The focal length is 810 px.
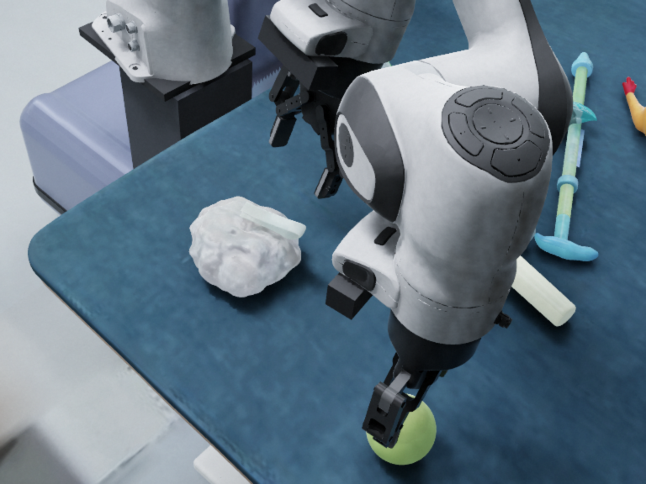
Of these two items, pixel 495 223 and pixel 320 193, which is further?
pixel 320 193

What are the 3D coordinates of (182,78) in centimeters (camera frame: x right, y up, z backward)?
(-19.7, 23.0, -114.1)

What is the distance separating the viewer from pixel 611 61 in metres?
1.272

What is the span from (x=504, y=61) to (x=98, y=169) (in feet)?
3.598

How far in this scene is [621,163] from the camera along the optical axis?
111.6cm

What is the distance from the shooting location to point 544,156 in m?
0.491

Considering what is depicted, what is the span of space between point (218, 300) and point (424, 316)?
383mm

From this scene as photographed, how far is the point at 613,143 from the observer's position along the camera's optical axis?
114.3 centimetres

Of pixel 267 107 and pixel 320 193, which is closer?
pixel 320 193

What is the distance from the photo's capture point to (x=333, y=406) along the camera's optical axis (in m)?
0.835

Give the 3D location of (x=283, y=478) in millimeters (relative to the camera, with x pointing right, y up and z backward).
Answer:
(-38, -227, -780)

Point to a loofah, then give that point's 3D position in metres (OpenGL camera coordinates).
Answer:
(250, 258), at (-0.078, -0.018, -0.875)

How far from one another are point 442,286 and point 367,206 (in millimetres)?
479

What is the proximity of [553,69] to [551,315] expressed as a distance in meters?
0.393

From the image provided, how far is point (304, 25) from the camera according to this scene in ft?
2.390

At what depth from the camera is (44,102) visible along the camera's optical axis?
1610 mm

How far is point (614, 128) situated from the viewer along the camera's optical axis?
3.818ft

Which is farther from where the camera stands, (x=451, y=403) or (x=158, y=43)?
(x=158, y=43)

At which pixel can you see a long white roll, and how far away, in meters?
(530, 290), 0.924 meters
